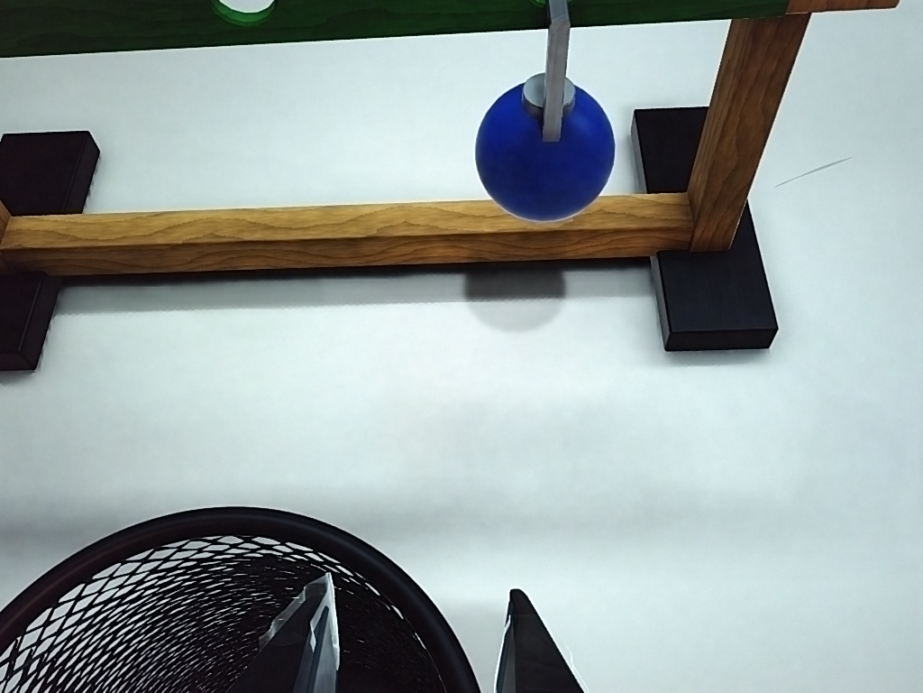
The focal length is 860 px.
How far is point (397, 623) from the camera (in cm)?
15.1
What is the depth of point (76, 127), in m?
0.346
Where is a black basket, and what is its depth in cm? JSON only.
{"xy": [373, 671], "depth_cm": 22.8}
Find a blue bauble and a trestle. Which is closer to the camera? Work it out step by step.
Blue bauble: pixel (542, 155), depth: about 19.3 cm
Trestle: pixel (695, 179), depth: about 27.1 cm
Comparison: 19.3 < 27.1
Closer: blue bauble
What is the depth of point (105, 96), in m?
0.355
